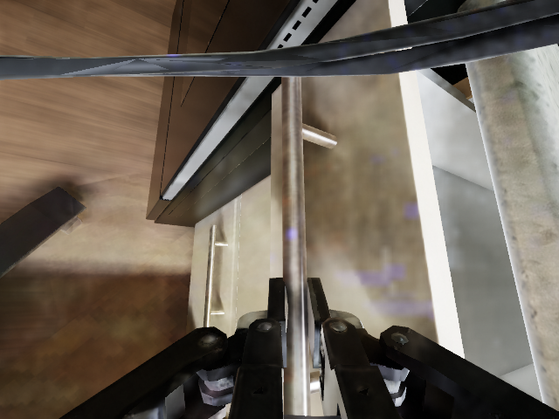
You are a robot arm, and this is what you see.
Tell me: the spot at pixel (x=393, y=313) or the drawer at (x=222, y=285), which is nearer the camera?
the spot at pixel (x=393, y=313)

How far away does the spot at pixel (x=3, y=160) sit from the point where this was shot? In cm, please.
approx. 67.8 centimetres

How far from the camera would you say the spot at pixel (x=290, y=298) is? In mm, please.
approx. 127 millimetres

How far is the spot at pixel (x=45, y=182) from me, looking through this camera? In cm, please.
approx. 71.2 centimetres

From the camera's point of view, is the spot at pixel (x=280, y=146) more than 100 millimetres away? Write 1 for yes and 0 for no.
1

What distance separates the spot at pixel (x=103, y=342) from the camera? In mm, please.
approx. 698 millimetres

